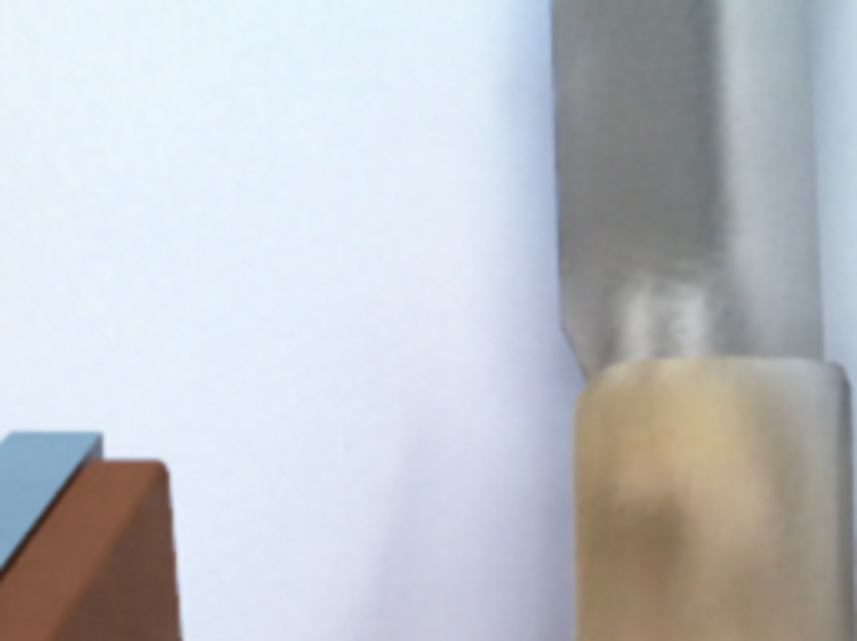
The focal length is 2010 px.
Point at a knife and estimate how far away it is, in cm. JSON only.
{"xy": [692, 134], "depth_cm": 17.7}
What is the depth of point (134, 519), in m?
0.08
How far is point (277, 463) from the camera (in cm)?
17.5
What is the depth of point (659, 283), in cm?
17.1
